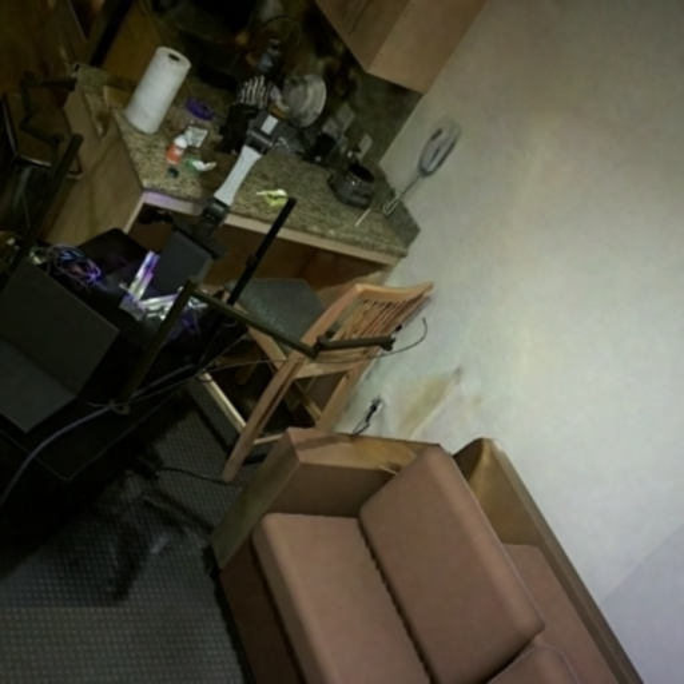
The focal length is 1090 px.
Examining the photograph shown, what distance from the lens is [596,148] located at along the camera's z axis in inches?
146.34

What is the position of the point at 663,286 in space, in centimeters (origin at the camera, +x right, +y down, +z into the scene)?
(100.7, -17.4, 341.8)

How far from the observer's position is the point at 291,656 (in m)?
3.365

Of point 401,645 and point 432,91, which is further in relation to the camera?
point 432,91

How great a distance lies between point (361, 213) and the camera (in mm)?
4448

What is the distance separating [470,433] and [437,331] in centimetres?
44.7

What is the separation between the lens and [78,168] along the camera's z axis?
415.2cm

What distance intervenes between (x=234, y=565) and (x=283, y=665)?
43.0 centimetres

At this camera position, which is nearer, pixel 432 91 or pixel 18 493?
pixel 18 493

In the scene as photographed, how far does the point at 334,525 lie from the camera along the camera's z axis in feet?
12.131

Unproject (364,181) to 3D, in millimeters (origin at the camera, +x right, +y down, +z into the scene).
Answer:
(89, -651, 4409)

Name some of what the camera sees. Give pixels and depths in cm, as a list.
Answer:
- dark grey round appliance (357, 191): 440.2 cm
- black rectangular panel (66, 349): 300.6 cm
- white paper towel roll (151, 88): 386.9 cm

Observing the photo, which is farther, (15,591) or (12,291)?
(15,591)

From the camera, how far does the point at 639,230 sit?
3.524 metres

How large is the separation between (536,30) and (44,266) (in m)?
1.983

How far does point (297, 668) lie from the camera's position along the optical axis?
3.336m

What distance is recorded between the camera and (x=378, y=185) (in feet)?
15.122

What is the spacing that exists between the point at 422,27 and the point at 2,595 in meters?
2.574
